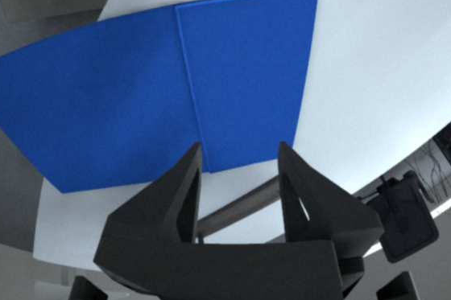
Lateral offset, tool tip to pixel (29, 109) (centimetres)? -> left 27.5 cm
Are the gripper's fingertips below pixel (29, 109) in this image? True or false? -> true
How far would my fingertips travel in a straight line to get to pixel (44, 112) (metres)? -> 0.289 m
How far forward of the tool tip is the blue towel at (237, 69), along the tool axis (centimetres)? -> 17.1 cm
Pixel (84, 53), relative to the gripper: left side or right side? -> left
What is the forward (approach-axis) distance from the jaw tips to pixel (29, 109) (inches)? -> 4.8 in
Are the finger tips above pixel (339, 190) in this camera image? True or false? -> true
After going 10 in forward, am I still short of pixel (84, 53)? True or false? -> false
